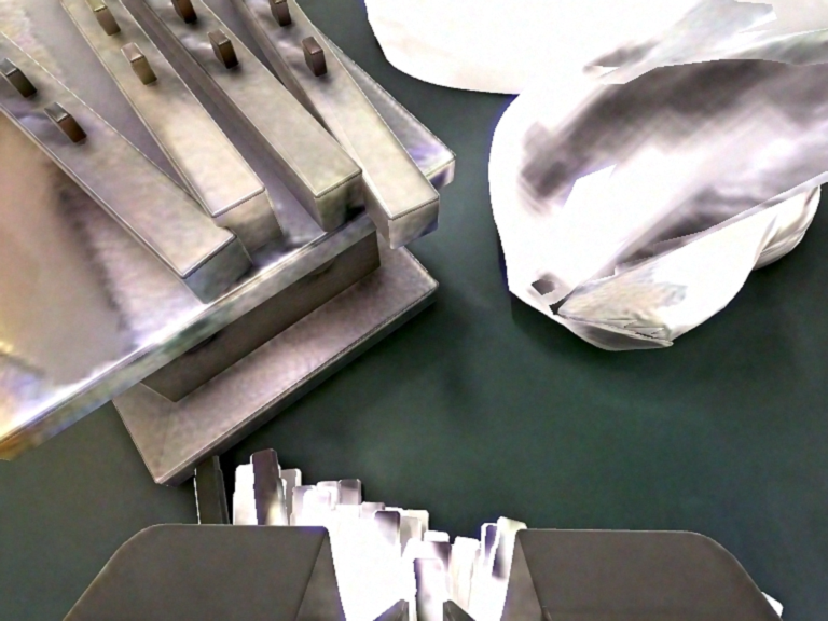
the metal bar at column 141, row 210 lateral offset from jaws (m; use signs: + is right):
-0.076
Vertical direction from the gripper axis to the metal bar at column 141, row 210 in wrist view:
up
jaw tips to the metal bar at column 141, row 210 forward along the gripper's pointing direction (m):
0.023
